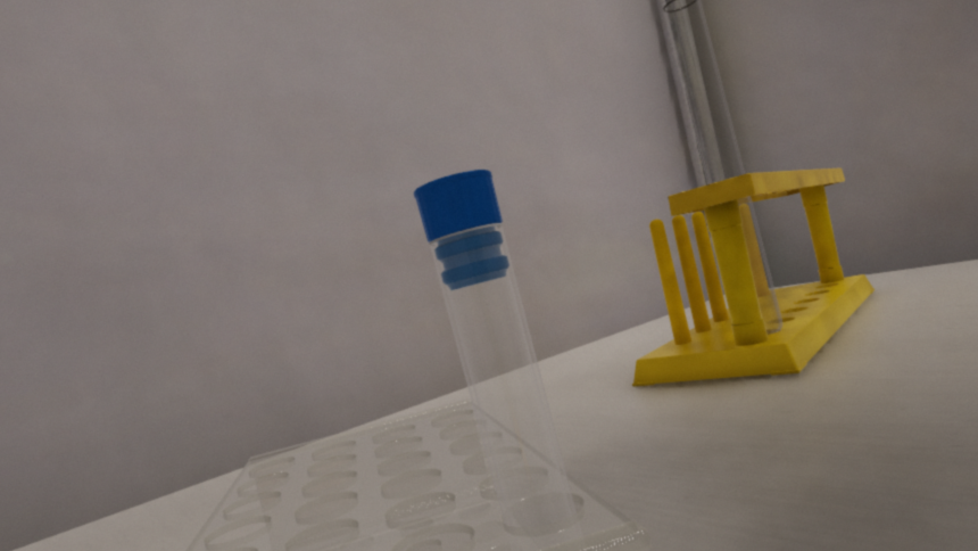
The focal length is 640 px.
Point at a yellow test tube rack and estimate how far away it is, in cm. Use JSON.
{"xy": [727, 356], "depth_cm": 30.4}
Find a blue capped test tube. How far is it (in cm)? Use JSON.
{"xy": [524, 432], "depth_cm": 9.7}
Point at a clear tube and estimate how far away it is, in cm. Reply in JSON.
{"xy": [718, 165], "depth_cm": 31.9}
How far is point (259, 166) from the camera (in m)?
0.446
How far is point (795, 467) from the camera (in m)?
0.184
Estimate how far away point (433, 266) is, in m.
0.520
